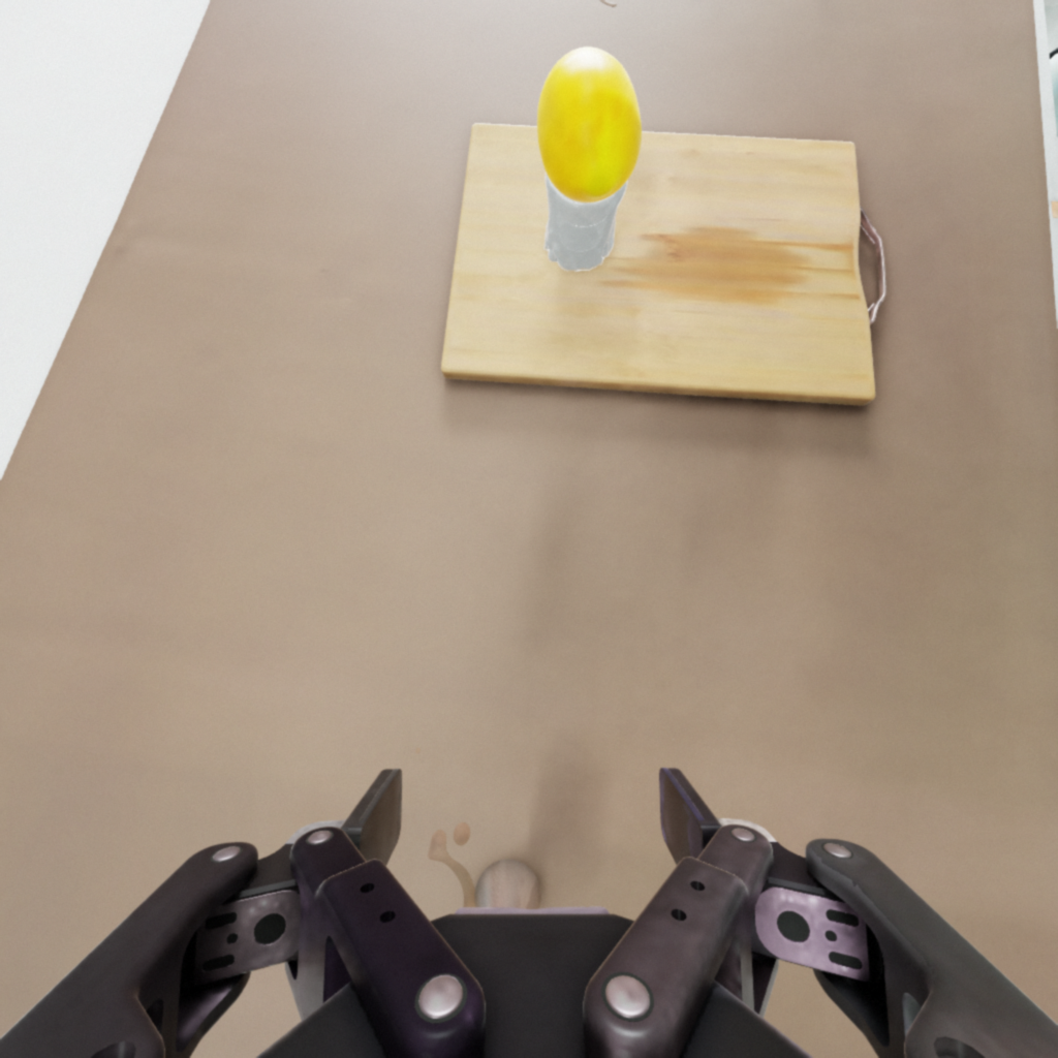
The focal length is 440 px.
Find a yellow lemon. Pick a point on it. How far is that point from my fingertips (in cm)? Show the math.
Where the fingertips would meet: at (531, 783), depth: about 15.8 cm
Yellow lemon: at (589, 132), depth: about 25.2 cm
Ahead = object depth - fingertip depth = 25.2 - 15.8 = 9.4 cm
Right of the fingertips: about 3.4 cm
Down from the fingertips: about -31.7 cm
Straight-line distance = sqrt(ahead^2 + right^2 + down^2) = sqrt(9.4^2 + 3.4^2 + (-31.7)^2) = 33.2 cm
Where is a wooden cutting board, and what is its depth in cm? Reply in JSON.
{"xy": [779, 237], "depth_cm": 36.0}
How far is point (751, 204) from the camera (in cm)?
36.7
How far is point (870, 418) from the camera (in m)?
0.342
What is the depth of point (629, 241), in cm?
36.1
